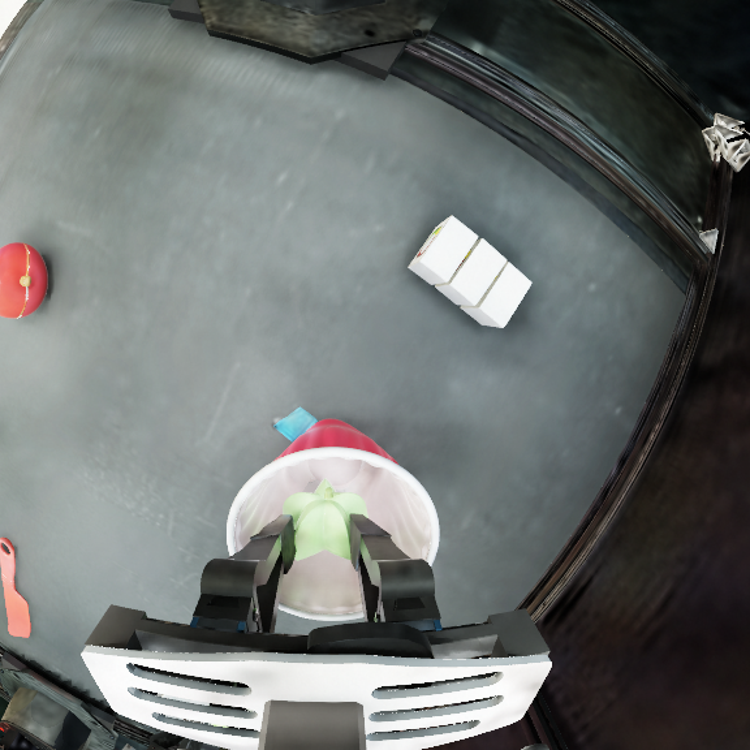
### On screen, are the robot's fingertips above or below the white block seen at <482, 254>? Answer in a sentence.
In the picture, the robot's fingertips are below the white block seen at <482, 254>.

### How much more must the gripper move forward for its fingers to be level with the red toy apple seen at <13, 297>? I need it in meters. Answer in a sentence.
The forward offset of the red toy apple seen at <13, 297> from the gripper's fingertips along the tool axis is 0.026m.

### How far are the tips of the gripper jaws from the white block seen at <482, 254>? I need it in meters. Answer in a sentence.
Measured from the fingertips, the white block seen at <482, 254> is 0.182m away.

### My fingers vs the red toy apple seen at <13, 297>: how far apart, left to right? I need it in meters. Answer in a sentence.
Compared with the fingertips, the red toy apple seen at <13, 297> sits off to the side by 0.220m to the left.

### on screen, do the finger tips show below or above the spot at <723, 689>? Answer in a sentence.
The finger tips appear above the spot at <723, 689> in the picture.

